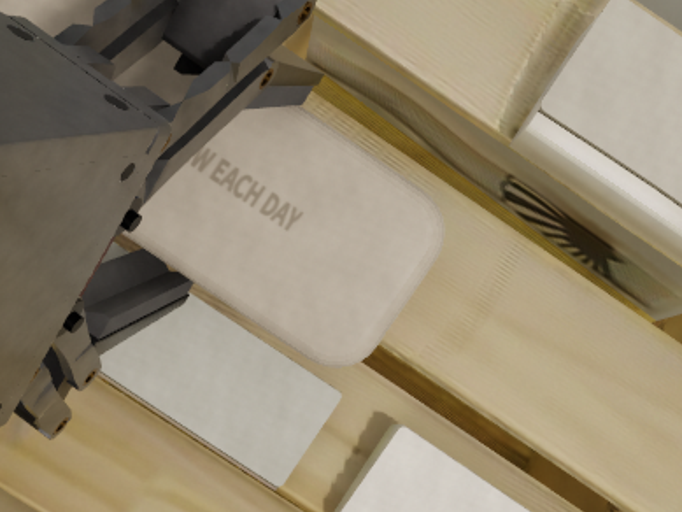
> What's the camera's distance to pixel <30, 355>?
about 19.9 centimetres
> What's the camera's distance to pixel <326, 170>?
about 30.0 centimetres
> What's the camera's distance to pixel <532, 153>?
about 31.1 centimetres
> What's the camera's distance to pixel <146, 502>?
about 45.6 centimetres
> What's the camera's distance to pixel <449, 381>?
about 36.2 centimetres
